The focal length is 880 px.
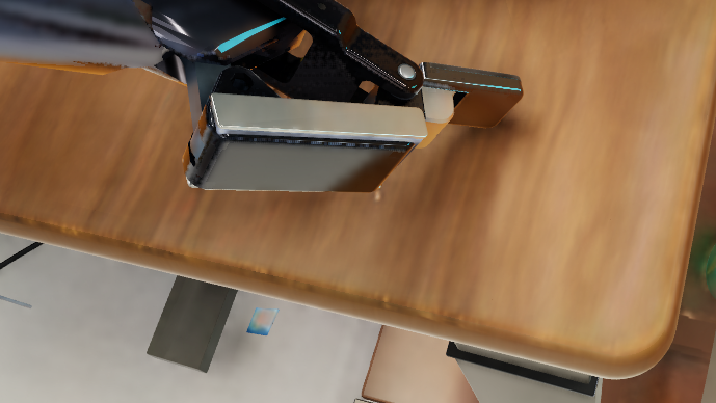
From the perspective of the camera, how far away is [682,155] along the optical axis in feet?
0.886

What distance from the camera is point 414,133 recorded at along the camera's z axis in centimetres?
23.7

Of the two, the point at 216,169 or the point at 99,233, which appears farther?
the point at 99,233

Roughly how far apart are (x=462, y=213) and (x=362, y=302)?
43 mm

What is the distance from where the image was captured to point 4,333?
1190 mm

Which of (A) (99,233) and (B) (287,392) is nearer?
(A) (99,233)

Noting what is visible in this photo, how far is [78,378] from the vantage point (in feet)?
3.735

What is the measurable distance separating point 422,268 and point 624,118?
0.268 ft

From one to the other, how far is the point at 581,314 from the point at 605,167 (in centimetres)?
4.9

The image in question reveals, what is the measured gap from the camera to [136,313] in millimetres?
1157

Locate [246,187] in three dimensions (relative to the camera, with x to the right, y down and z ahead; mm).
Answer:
(-30, -4, 241)

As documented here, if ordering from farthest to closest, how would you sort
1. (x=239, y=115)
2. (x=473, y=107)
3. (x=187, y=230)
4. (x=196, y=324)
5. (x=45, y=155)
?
(x=196, y=324)
(x=45, y=155)
(x=187, y=230)
(x=473, y=107)
(x=239, y=115)

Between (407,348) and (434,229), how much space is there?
717mm

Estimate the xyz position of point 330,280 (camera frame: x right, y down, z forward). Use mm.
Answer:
(-9, 25, 281)

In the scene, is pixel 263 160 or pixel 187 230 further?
pixel 187 230

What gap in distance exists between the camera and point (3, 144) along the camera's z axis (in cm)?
33.3

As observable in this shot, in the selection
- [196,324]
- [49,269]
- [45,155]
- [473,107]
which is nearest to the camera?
[473,107]

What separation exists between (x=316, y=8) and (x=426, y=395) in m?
0.761

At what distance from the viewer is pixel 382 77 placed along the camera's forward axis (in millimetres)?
249

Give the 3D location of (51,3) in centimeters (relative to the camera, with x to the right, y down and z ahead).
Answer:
(-7.4, -4.8, 21.7)

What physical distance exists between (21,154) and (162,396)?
2.702 ft

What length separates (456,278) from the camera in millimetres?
271

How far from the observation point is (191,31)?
0.761 feet
